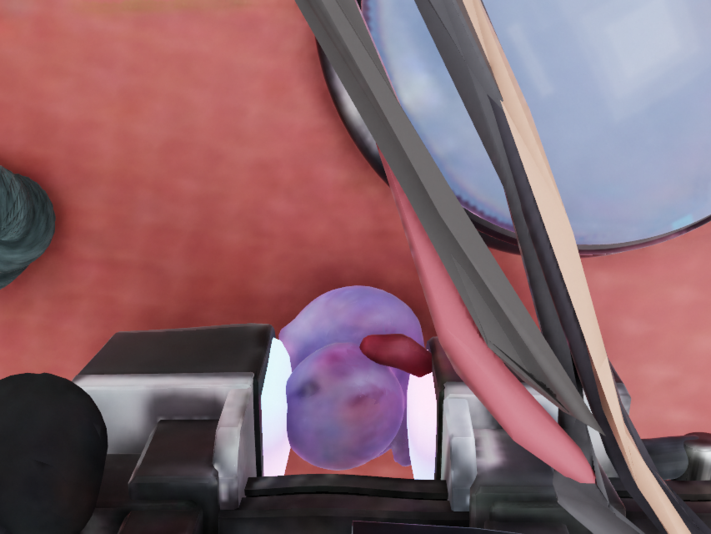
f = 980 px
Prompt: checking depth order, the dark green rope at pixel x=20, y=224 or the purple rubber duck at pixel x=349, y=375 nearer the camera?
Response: The purple rubber duck

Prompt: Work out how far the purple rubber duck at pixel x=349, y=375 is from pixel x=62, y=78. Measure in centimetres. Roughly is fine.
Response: Approx. 8 cm

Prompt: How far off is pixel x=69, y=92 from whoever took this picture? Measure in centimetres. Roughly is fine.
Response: Approx. 18 cm

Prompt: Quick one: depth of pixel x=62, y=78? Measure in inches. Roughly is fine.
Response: Approx. 7 in

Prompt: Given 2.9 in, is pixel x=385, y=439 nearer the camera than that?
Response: Nope

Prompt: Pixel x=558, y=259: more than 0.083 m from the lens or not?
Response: Nope

